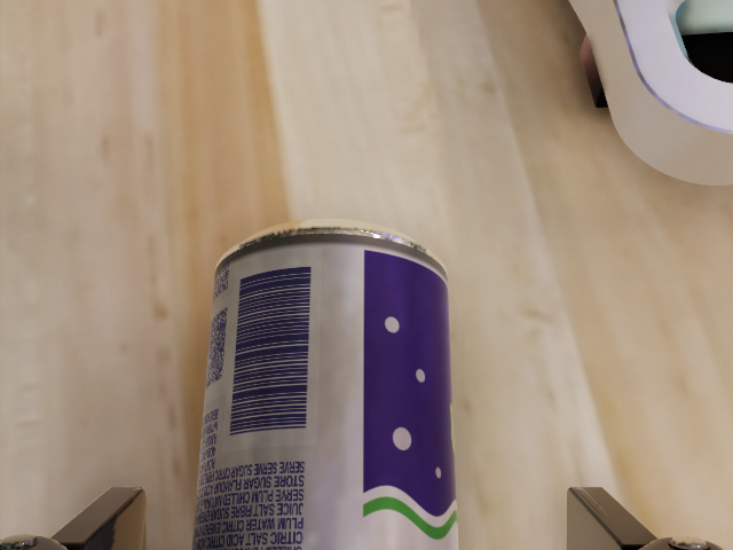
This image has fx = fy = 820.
Question: aim check on the point at 701,444, tolerance 4 cm
Write 1 for yes and 0 for no.
Answer: 0

Question: Nearer to the end effector: the point at 416,146 or the point at 331,44?
Answer: I'd say the point at 416,146.

Question: What's the approach-axis offset to the point at 701,444 from the fingertips (cm)?
Answer: 2.3 cm along the approach axis.

